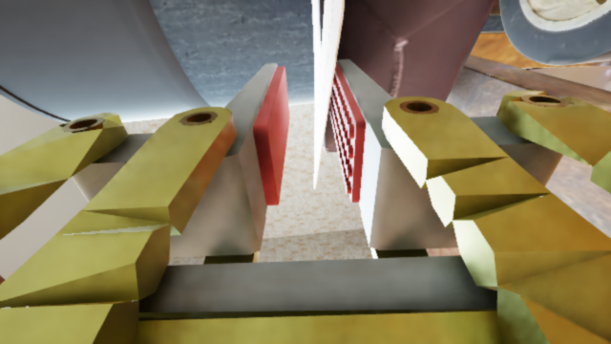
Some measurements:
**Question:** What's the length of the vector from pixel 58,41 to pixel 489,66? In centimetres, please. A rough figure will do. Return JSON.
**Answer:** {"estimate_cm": 52}

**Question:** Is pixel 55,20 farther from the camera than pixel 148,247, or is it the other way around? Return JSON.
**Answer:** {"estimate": "pixel 55,20"}

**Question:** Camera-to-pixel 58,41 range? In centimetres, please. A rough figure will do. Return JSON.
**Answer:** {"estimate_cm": 37}

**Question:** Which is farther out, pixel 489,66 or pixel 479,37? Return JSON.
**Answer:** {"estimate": "pixel 479,37"}

